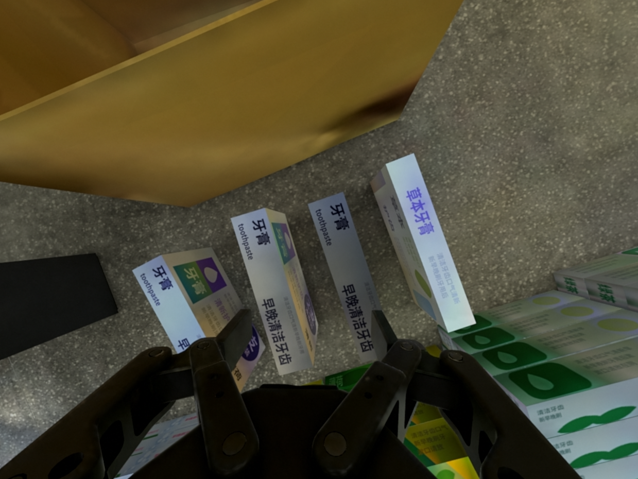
Operator: Give the 3D distance separating the point at (208, 255) and the box near (359, 302).
Robot: 0.292 metres.
Operator: From the camera's point of view, which is nearer: the point at (55, 184) or the point at (547, 348)?
Robot: The point at (55, 184).
Operator: What's the depth of the box near (359, 302) in this frame?
Robot: 0.292 metres.
Operator: Depth of the point at (208, 255) from the viewer?
Robot: 0.408 metres.
Operator: closer to camera: the point at (182, 303) or the point at (214, 191)?
Robot: The point at (182, 303).
Operator: Depth estimate for the point at (259, 352), please.
Robot: 0.408 metres.
Operator: What's the as-the-crow-flies distance from the point at (66, 305) to the point at (55, 184)?
Robot: 0.247 metres.
